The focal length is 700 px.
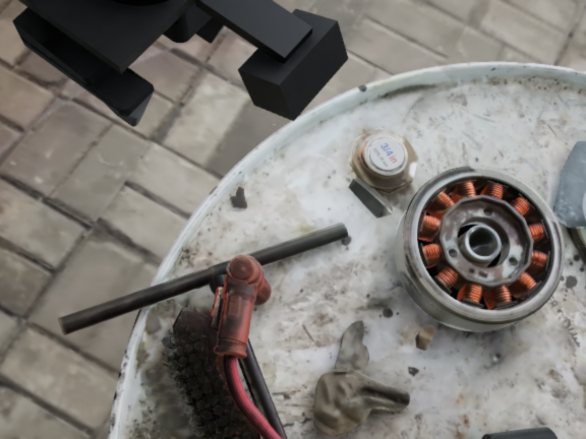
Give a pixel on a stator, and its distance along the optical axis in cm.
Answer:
(483,270), 47.3 cm

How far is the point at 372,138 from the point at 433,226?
9.6 centimetres

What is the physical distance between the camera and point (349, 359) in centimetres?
47.7

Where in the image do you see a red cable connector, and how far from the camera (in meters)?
[232,322], 0.440 meters

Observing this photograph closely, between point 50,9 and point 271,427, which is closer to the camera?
point 50,9

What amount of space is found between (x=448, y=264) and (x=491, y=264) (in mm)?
61

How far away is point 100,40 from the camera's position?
30.8 cm

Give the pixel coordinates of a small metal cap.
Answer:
(377, 154)

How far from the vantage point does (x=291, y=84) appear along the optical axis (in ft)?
0.972

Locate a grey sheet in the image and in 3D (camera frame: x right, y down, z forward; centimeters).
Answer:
[570, 200], at (21.4, -1.5, 53.0)

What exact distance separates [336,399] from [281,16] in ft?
0.863

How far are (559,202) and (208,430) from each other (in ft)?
1.012

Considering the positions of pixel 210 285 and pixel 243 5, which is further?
pixel 210 285

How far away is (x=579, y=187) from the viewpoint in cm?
53.4

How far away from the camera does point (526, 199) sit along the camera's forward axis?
494mm

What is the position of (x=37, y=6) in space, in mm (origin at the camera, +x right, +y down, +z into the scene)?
(-112, -93, 312)

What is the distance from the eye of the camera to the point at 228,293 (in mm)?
448

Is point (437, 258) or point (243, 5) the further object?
point (437, 258)

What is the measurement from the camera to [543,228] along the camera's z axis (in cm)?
48.5

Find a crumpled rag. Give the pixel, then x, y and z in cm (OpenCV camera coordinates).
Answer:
[353, 403], at (4.0, 12.1, 45.7)

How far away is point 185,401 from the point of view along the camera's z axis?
0.441 m

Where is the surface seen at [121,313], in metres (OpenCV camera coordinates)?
(-0.110, 0.060, 0.455)
